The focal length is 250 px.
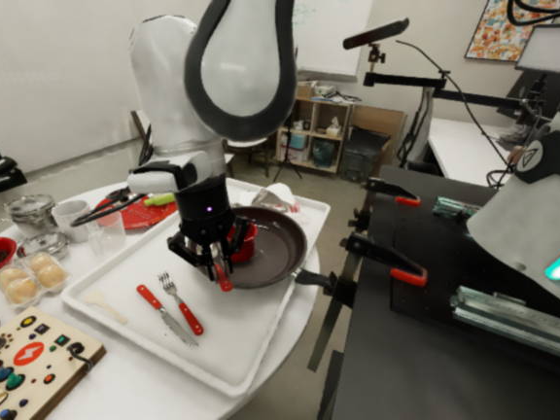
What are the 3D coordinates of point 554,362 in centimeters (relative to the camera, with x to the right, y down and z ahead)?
(26.0, 14.4, 24.1)

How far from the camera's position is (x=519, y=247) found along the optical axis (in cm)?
28.1

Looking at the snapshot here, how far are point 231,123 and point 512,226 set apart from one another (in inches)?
12.98

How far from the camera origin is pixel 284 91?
208 mm

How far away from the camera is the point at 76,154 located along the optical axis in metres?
1.484

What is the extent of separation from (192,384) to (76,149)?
167.0 cm

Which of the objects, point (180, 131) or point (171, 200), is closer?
point (180, 131)

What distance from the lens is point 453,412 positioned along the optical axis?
0.208 m

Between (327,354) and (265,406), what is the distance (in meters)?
0.360

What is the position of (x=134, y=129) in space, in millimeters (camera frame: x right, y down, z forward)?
(-1098, -607, 1819)

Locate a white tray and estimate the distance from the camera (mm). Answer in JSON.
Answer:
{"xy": [231, 313], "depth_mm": 531}

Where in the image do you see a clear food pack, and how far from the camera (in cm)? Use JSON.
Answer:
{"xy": [11, 278], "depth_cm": 48.1}

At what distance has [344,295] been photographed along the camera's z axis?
1.208 feet

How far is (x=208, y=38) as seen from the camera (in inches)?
7.37

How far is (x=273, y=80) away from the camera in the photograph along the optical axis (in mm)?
199

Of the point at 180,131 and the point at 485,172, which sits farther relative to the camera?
the point at 485,172

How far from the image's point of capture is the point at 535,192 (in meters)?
0.269

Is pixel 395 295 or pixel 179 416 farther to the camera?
pixel 179 416

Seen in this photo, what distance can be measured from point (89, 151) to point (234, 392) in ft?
5.820
